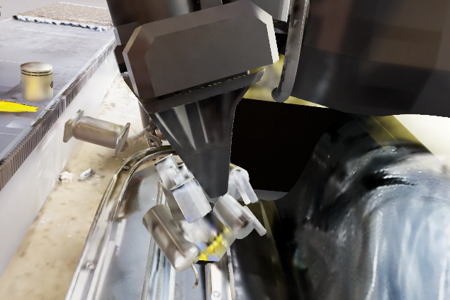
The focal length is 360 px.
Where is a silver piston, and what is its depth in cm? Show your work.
Pixel: (35, 79)
Opposite edges: (35, 61), (37, 101)
Apparent span = √((37 - 35)² + (101 - 61)²) = 40 px
True span ≈ 7.6 cm
Depth = focal length × true span / apparent span = 360 × 7.6 / 40 = 68.4 cm
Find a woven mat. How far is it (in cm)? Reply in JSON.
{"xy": [93, 19], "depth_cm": 161.5}
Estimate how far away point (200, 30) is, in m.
0.139
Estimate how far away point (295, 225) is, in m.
0.312
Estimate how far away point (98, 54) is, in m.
1.108
